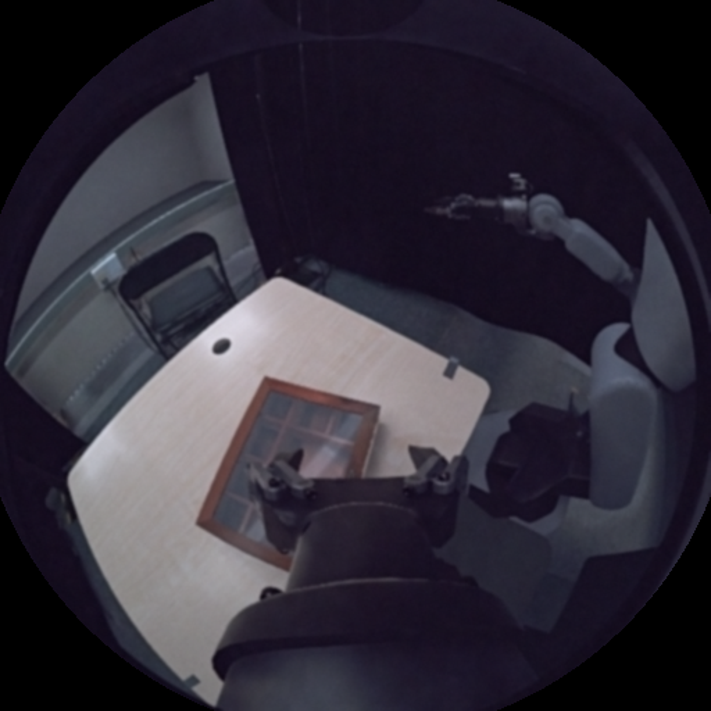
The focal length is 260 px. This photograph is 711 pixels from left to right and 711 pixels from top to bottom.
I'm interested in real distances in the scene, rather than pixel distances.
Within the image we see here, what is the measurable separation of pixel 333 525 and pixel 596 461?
0.622 metres

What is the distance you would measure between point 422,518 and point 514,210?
0.620 meters

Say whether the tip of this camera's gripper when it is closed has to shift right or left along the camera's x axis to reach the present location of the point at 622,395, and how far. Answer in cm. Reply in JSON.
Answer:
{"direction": "right", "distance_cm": 42.1}

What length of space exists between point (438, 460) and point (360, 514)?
75 mm

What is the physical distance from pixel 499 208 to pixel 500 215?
1.7 cm

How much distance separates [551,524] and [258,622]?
3.210 ft

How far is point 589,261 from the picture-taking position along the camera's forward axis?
0.400 meters

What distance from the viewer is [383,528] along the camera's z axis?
0.212 feet

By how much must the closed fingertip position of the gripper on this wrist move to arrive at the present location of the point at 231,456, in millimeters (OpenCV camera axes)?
(-177, 62, 108)

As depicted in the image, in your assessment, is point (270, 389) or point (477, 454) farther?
point (477, 454)

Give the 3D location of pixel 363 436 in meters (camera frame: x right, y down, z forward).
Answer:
(0.010, 0.111, 0.348)

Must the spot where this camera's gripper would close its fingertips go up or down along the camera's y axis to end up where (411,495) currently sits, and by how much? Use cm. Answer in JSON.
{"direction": "up", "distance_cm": 2.0}

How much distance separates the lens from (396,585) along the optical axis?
0.032 m

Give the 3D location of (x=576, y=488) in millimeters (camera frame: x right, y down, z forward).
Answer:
(600, 360, 470)

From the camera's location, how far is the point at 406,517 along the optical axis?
0.076 metres

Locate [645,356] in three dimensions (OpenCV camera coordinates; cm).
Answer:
(42.2, 0.1, 21.6)

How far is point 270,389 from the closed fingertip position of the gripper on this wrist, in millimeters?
223

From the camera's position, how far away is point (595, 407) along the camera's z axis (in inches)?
12.29

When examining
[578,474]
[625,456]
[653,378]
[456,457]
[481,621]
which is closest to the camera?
[481,621]

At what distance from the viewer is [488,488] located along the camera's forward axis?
2.190 feet

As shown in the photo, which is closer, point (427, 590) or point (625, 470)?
point (427, 590)

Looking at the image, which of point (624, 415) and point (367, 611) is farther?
point (624, 415)

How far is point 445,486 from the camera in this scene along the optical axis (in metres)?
0.102

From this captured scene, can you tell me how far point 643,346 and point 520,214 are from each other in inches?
14.92

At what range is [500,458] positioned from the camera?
0.658 m

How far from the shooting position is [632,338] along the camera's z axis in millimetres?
255

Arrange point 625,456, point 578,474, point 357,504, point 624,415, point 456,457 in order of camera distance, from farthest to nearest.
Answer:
1. point 578,474
2. point 625,456
3. point 624,415
4. point 456,457
5. point 357,504
